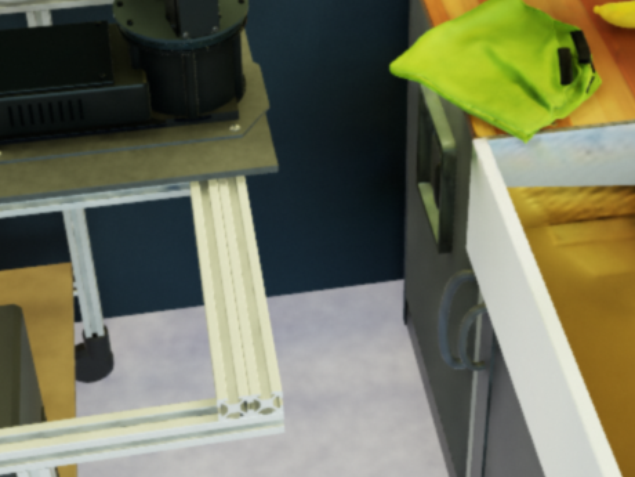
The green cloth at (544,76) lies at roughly 1085 mm from the camera.
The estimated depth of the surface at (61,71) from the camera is 1009 mm.
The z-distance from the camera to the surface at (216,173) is 996 mm.
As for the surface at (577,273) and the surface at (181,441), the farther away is the surface at (577,273).
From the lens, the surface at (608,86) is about 1089 mm away.
